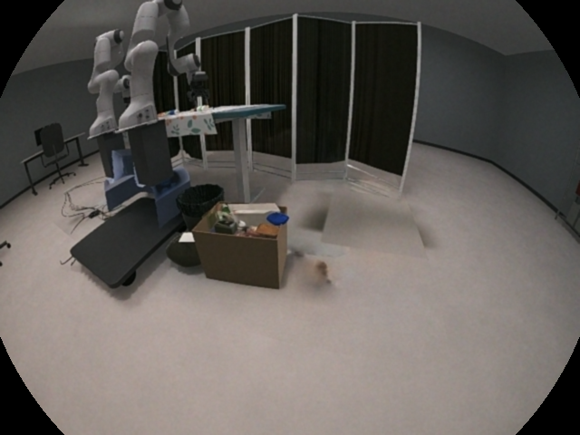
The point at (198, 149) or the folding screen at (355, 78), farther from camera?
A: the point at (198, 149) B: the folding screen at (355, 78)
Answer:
A
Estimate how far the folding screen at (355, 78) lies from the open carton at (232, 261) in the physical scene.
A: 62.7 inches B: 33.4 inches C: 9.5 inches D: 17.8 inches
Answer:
A
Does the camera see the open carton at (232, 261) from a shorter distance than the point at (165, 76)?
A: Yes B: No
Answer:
A
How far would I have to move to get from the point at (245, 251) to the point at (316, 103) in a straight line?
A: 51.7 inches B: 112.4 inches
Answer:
A
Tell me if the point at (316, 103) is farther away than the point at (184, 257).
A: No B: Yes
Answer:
B
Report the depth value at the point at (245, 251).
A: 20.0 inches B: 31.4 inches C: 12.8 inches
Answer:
B
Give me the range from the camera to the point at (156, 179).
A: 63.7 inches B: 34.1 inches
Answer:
B
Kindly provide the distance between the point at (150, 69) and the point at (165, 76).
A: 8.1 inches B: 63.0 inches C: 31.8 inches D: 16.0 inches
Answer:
B
